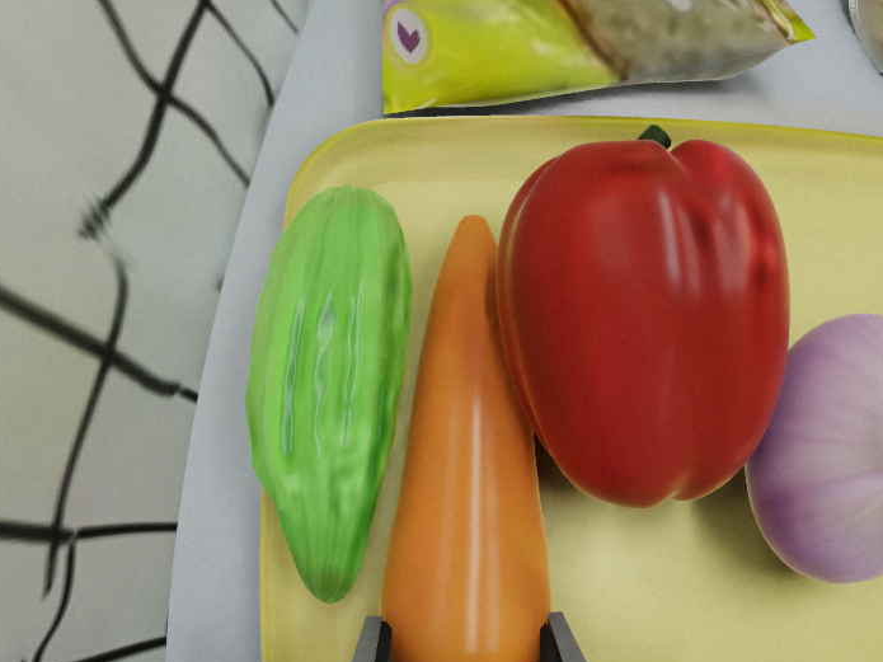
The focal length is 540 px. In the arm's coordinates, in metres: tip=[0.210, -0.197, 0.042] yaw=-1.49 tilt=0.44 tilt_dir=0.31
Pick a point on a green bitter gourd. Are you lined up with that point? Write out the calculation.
Green bitter gourd: at (323, 499)
Spot straight below the gripper: (470, 616)
Error right in the image ≈ -0.034 m
Error up in the image ≈ 0.038 m
Image right, in the arm's axes = (cos(yaw), sin(yaw)) = (cos(-1.49), sin(-1.49)) = (0.081, -0.997)
Image up, in the arm's axes = (-sin(yaw), cos(yaw)) = (0.997, 0.081)
Move = error right * image right + error up * image up = -0.034 * (0.081, -0.997) + 0.038 * (0.997, 0.081) = (0.035, 0.037) m
Target = tip + move = (0.210, -0.197) + (0.035, 0.037) = (0.245, -0.160) m
Distance to move = sqrt(0.035^2 + 0.037^2) = 0.051 m
Lined up (within 0.02 m)? 0.051 >= 0.02, so no
